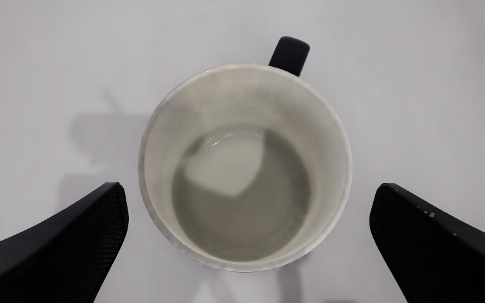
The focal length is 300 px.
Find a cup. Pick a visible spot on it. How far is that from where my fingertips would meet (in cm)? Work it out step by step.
Where the fingertips would meet: at (249, 200), depth ≈ 12.1 cm
Cup: at (214, 163), depth ≈ 19.9 cm
Forward = object depth - fingertip depth = 19.9 - 12.1 = 7.8 cm
Right of the fingertips ≈ -2.2 cm
Down from the fingertips ≈ -1.1 cm
Total distance = √(forward² + right² + down²) = √(7.8² + (-2.2)² + (-1.1)²) = 8.2 cm
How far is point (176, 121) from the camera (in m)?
0.144
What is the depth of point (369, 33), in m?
0.237
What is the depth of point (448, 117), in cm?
21.9
